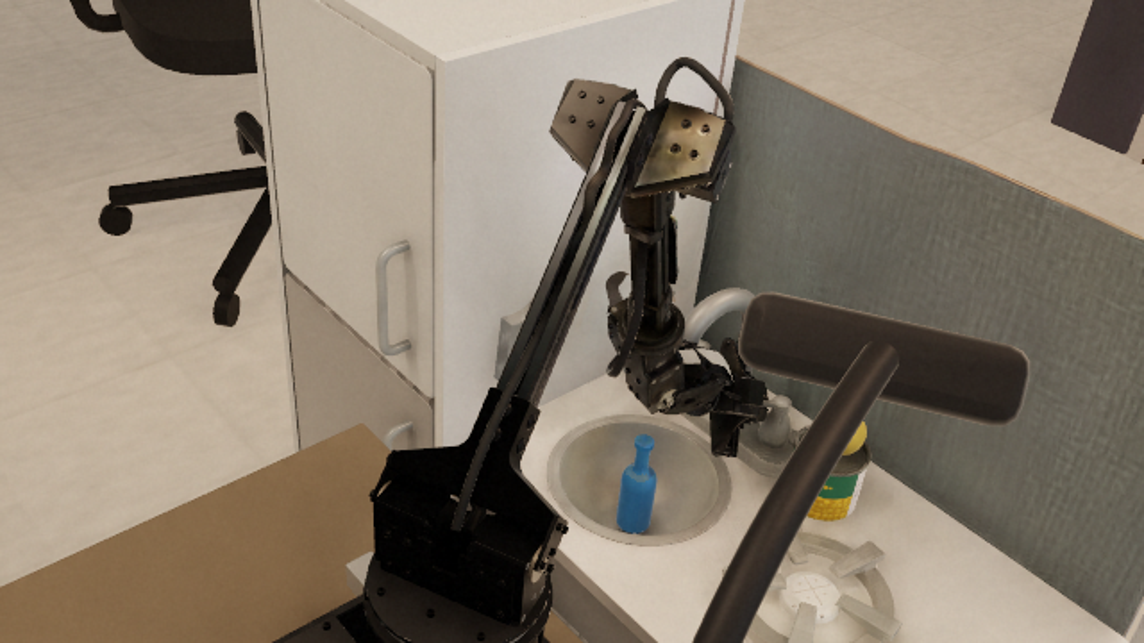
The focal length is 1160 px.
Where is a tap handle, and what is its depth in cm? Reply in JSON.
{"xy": [776, 429], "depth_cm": 102.8}
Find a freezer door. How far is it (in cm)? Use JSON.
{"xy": [351, 143], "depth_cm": 95.4}
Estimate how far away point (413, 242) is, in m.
0.930
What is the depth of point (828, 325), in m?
0.368
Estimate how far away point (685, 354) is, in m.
0.912
